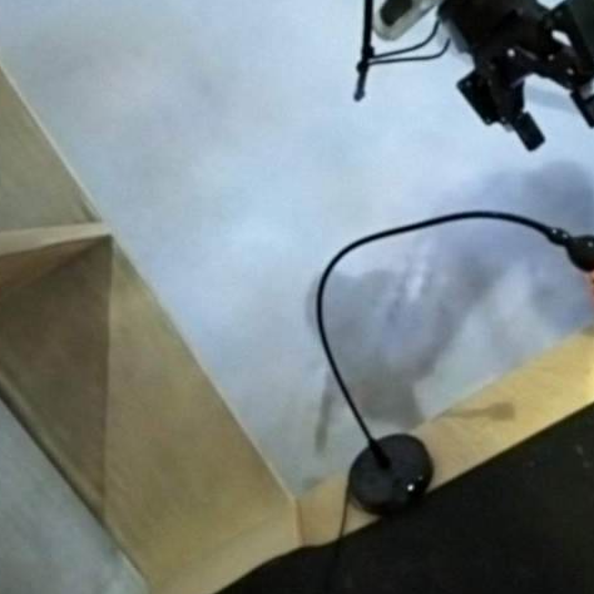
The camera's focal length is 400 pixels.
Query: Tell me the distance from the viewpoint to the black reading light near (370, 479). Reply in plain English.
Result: 56.3 centimeters from the camera.
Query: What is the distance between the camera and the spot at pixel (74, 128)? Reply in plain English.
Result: Depth: 81.1 centimeters.
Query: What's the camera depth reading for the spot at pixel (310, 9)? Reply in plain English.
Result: 81.2 centimeters from the camera.
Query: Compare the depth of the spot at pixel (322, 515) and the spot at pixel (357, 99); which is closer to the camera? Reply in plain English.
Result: That's the spot at pixel (357, 99).
